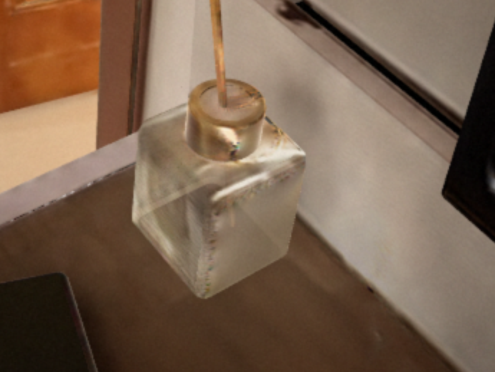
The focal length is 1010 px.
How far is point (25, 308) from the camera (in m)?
0.406
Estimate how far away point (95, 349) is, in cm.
41.6
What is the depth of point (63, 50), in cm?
163.0
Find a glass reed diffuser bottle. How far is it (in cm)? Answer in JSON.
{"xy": [233, 186], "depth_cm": 40.0}
